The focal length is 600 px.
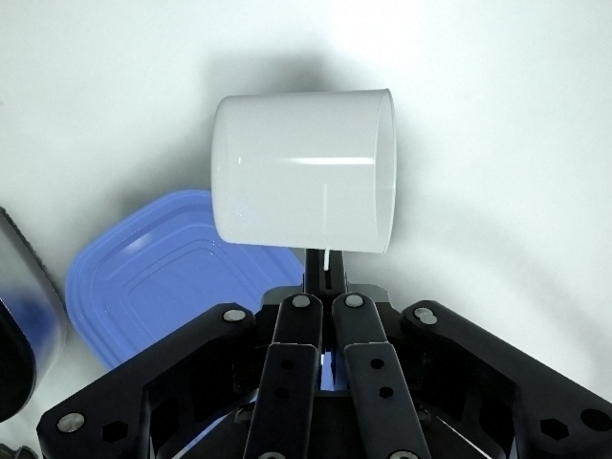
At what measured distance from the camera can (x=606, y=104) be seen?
0.280m

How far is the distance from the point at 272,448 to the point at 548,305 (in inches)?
9.61

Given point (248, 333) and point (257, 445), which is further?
point (248, 333)

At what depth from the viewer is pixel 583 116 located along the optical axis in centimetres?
28.2

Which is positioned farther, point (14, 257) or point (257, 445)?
point (14, 257)

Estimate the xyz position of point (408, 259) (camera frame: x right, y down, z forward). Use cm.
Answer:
(5.3, 1.5, 30.9)

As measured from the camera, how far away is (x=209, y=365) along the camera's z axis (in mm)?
168

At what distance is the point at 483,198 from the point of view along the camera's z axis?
297 mm

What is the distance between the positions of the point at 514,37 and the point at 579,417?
0.193 m

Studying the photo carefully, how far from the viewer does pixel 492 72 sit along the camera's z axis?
0.901 feet

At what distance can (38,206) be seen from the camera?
296mm

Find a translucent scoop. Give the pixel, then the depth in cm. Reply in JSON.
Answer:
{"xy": [325, 139], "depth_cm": 15.7}

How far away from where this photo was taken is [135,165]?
0.948ft

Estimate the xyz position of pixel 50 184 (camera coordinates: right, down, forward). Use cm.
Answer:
(-12.4, -2.2, 29.2)

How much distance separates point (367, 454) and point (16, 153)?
0.239 m

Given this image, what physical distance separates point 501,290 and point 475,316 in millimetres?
19

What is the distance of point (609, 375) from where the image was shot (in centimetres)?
33.6
